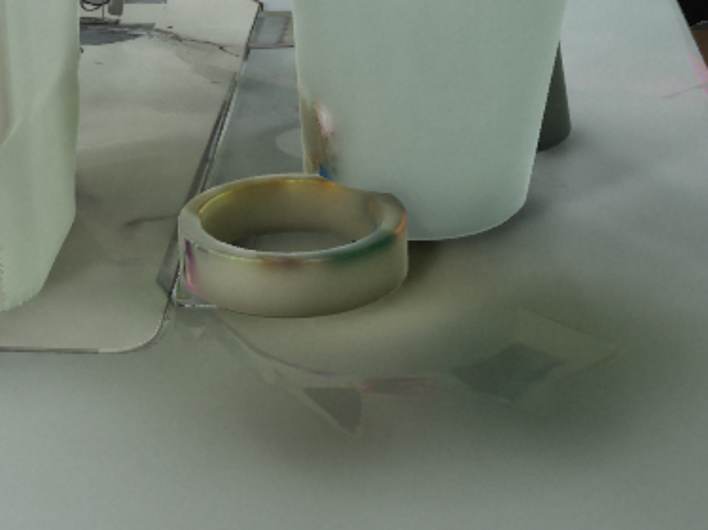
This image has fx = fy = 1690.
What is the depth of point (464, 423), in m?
0.558
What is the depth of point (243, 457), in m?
0.545
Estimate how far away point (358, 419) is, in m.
0.564
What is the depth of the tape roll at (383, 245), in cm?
65.5
